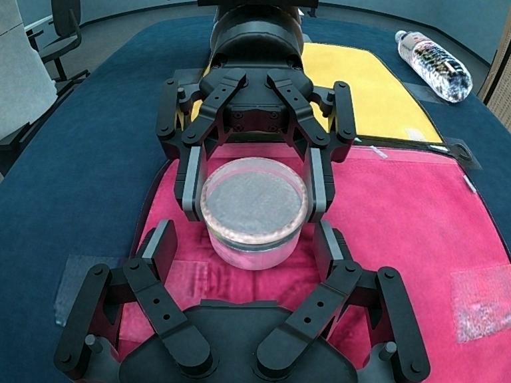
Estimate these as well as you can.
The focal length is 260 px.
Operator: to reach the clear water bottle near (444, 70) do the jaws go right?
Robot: Yes.
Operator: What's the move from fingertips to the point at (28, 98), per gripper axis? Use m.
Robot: Left: 0.317 meters, up: 0.090 meters, forward: 0.160 meters.
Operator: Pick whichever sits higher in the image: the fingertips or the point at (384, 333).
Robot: The fingertips.
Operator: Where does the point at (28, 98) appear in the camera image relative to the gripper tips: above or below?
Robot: Above.
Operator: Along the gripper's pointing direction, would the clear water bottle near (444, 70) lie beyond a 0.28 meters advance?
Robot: No.
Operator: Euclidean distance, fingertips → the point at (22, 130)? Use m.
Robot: 0.351 meters.
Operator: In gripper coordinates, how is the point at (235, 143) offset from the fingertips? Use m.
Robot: Left: 0.011 meters, up: 0.025 meters, forward: 0.089 meters.
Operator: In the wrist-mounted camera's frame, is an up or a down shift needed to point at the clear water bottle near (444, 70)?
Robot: Up.
